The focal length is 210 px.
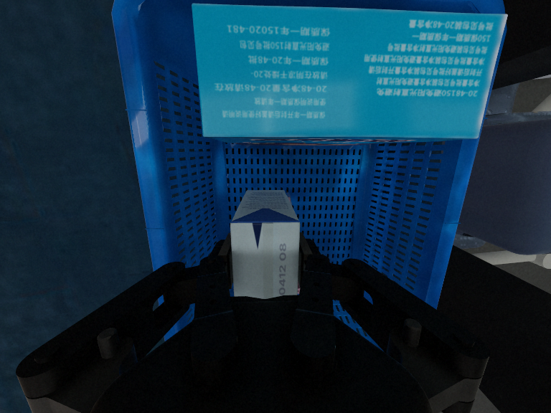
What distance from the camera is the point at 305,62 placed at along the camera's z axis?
90 mm

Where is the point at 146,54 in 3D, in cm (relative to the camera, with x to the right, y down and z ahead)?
(-8.8, -10.4, 14.2)

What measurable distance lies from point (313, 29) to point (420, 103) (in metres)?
0.059

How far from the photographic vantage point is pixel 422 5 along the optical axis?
0.141 metres

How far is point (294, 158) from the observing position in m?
0.258

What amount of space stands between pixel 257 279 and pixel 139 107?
143 millimetres

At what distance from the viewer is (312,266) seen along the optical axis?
10.5cm

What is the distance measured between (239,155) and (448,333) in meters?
0.235

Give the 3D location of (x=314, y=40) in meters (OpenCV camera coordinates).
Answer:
(0.017, -0.071, 0.088)

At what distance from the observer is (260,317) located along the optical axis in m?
0.074

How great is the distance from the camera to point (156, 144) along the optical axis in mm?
155

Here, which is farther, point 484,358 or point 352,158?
point 352,158

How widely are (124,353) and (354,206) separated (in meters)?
0.267

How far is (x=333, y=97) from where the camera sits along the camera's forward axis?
3.72 inches

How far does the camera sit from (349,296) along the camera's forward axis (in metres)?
0.106

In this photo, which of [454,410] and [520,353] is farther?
[520,353]
